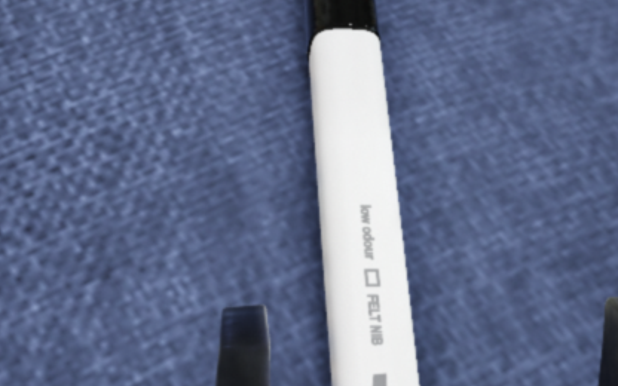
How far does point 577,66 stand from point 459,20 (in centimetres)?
3.4

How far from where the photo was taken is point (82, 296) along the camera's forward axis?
0.716 ft

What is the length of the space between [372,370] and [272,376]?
26 mm

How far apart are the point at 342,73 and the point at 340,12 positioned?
0.063 ft

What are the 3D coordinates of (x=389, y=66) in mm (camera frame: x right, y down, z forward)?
(21, -33, 262)

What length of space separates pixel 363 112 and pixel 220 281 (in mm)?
51

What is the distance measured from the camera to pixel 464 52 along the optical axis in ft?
0.872

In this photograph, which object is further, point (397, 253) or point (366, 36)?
point (366, 36)

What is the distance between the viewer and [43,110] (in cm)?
24.7

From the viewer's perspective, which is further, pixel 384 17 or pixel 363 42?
pixel 384 17

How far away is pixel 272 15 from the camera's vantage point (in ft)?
0.883

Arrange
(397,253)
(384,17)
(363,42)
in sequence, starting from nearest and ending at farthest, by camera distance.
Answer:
1. (397,253)
2. (363,42)
3. (384,17)

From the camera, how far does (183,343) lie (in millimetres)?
213

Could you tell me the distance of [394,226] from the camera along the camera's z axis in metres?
0.214

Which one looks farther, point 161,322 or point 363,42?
point 363,42

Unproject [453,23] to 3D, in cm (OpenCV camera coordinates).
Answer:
(3.9, -4.6, 27.2)

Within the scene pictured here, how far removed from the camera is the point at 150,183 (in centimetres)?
23.6

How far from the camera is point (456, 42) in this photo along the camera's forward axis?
26.8 centimetres

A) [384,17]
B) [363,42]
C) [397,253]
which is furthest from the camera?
[384,17]

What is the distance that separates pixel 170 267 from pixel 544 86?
109 millimetres

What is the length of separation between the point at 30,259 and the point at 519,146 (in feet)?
0.394

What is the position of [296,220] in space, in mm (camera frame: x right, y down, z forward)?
(-3, 6, 233)

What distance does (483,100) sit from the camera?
257 mm
